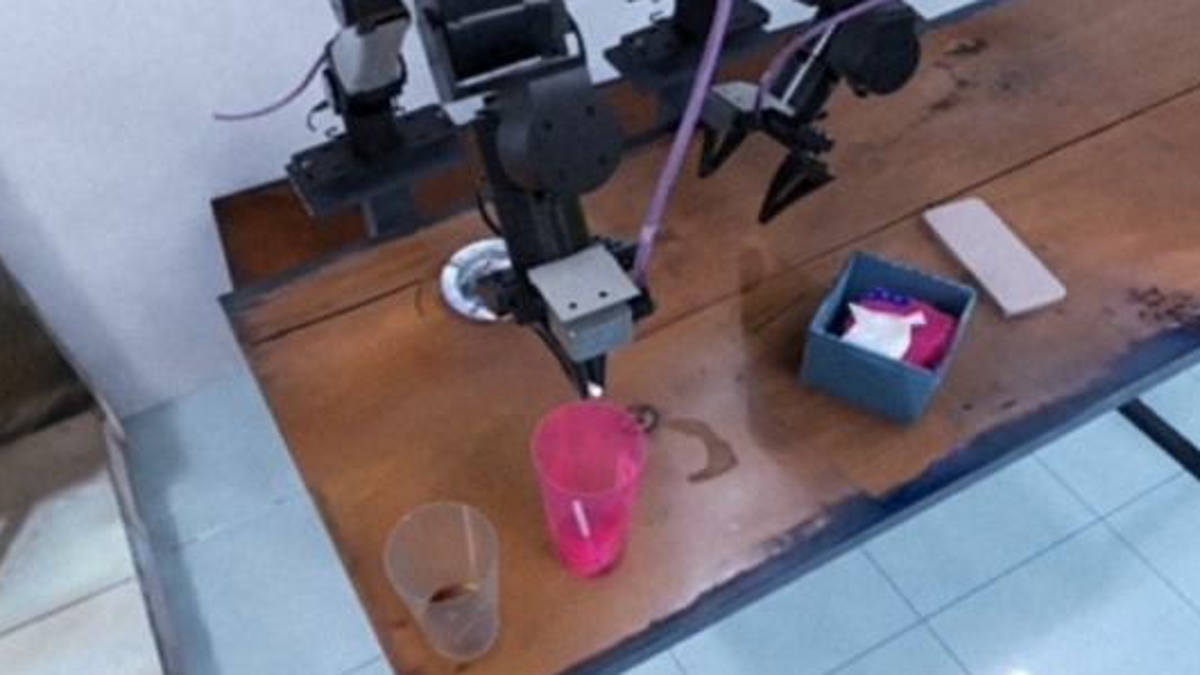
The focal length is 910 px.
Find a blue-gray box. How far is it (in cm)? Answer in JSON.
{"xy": [834, 374], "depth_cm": 86.5}
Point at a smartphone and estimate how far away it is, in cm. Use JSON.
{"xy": [1017, 293], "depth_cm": 93.8}
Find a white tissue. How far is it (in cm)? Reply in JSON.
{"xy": [893, 329], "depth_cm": 83.4}
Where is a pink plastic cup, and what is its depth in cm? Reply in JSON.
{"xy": [578, 501], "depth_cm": 66.7}
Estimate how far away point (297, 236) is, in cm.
152.4
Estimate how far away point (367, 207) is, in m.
1.18
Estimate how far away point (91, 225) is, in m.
1.54
